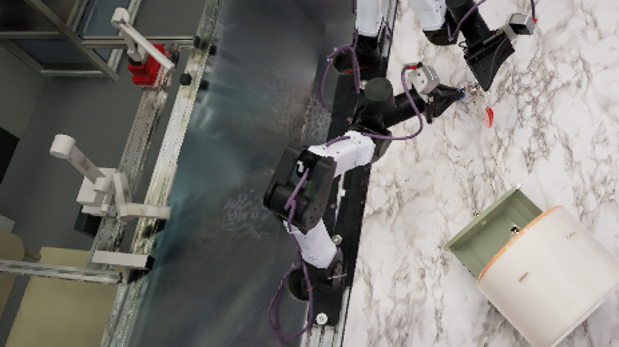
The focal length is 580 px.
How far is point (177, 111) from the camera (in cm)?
164.8
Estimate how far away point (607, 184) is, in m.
1.32
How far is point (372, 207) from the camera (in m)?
1.40
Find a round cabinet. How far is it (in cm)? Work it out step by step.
Location: (559, 263)
Edges: (491, 302), (578, 220)
Apparent span = √((578 - 491)² + (302 - 220)²) = 120 px
Physical span ≈ 22.6 cm
Distance from the camera = focal length × physical span / apparent span = 580 × 22.6 / 120 = 109.2 cm
